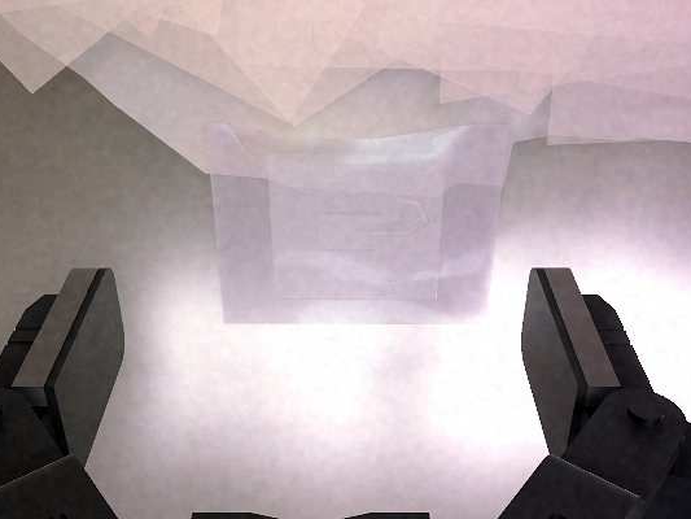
Between point (652, 325) and point (131, 72), the nearer to the camera turns out to be point (131, 72).
The camera is separated from point (617, 373) by 5.4 in.
The camera depth at point (687, 465) is 4.8 in.
The range from the camera to point (551, 162) is 7.5 in.
The depth of point (141, 266) is 8.1 in.
